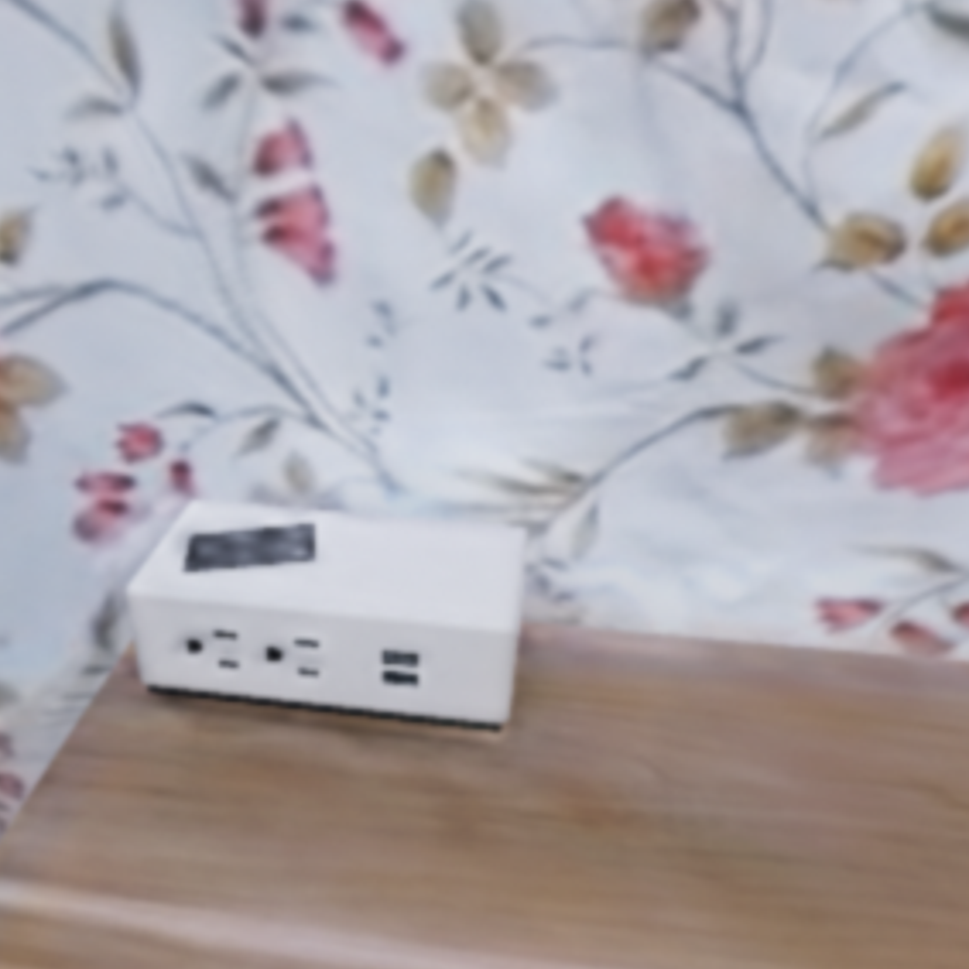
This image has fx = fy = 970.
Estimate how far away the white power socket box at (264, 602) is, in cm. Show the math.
Physical span ≈ 13.9 cm
Opposite edges: (126, 587), (519, 630)
Span in the image = √((519 − 126)² + (630 − 587)²) = 395 px
Distance = focal length × physical span / span in the image = 970 × 13.9 / 395 = 34.1 cm
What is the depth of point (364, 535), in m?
0.376
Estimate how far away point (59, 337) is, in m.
0.382
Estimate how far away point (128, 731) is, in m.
0.353
